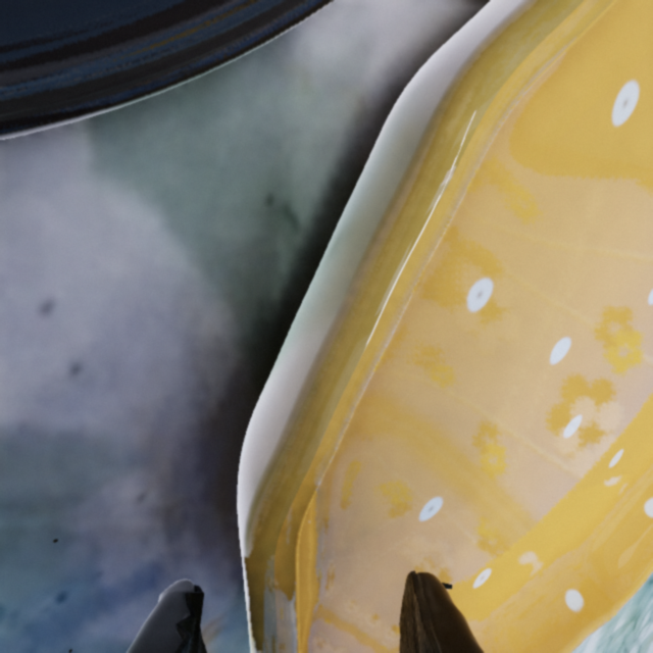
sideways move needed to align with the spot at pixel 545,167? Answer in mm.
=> Right: 37 millimetres
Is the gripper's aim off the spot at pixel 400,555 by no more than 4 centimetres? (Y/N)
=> Y
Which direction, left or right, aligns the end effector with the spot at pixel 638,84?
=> Right
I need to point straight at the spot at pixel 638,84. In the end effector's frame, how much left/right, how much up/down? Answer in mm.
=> Right: 52 millimetres, then up: 66 millimetres
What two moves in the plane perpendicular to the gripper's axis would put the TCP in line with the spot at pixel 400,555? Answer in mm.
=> Right: 19 millimetres, then down: 18 millimetres
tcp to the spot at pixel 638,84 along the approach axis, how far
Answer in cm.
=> 4.2 centimetres
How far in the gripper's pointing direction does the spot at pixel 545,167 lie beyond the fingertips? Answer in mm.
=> 32 millimetres
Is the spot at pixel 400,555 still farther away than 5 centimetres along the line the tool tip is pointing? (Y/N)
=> N
